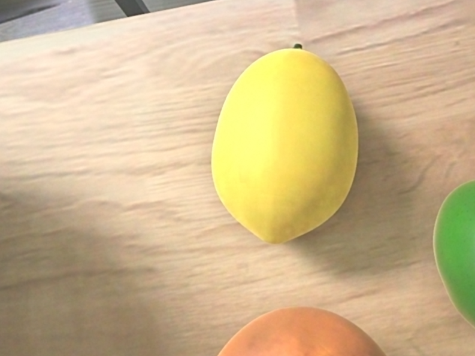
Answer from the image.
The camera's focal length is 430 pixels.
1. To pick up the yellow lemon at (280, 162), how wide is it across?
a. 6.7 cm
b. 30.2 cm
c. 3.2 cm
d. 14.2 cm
a. 6.7 cm
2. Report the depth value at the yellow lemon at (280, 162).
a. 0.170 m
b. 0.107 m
a. 0.170 m
